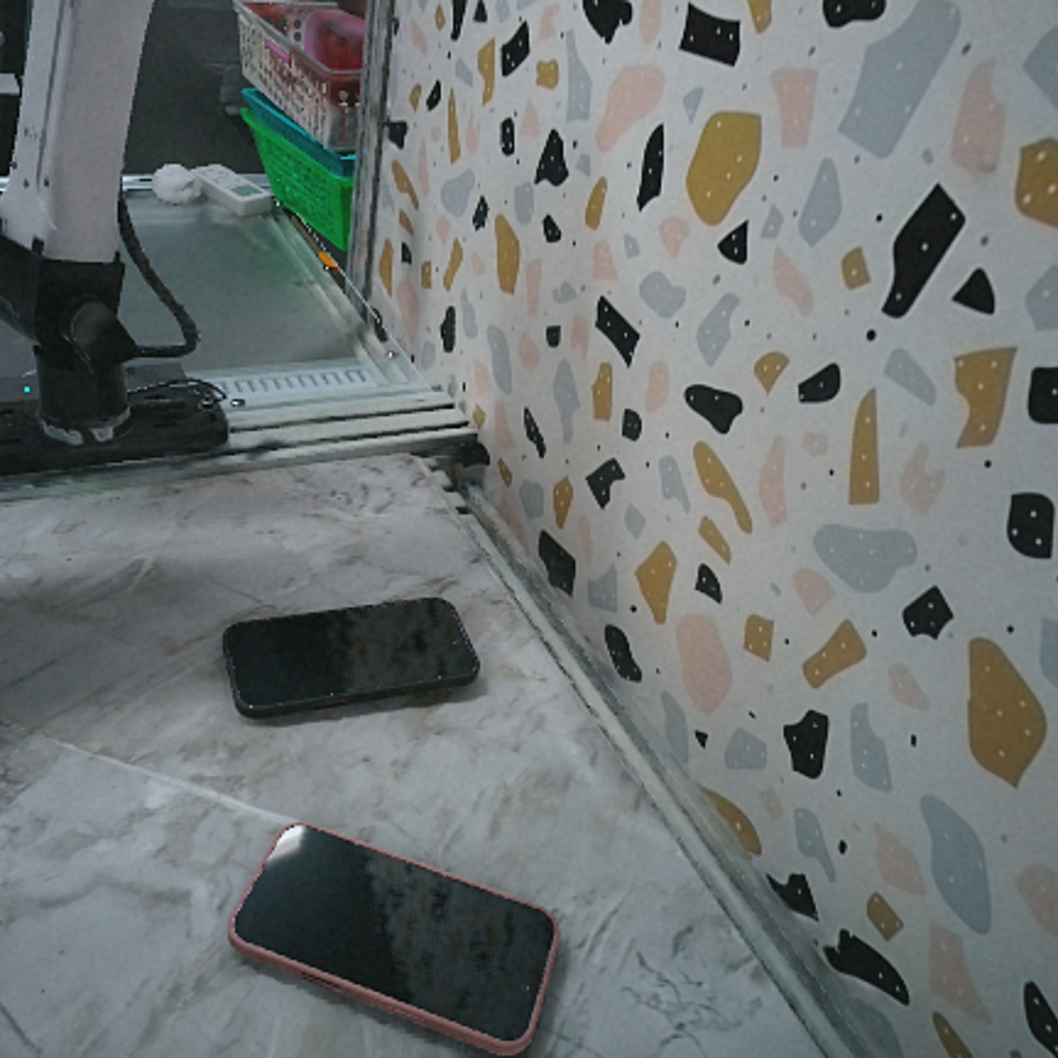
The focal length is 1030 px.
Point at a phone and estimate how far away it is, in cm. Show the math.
Position in the image: (307, 892)
Edge pixels: (257, 876), (543, 983)
Apparent span = sqrt((543 - 257)**2 + (983 - 876)**2) = 305 px
Real span ~ 14.6 cm
Depth = focal length * real span / apparent span = 1030 * 14.6 / 305 = 49.3 cm
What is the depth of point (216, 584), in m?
0.679
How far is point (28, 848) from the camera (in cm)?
50.8
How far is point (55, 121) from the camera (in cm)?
61.7
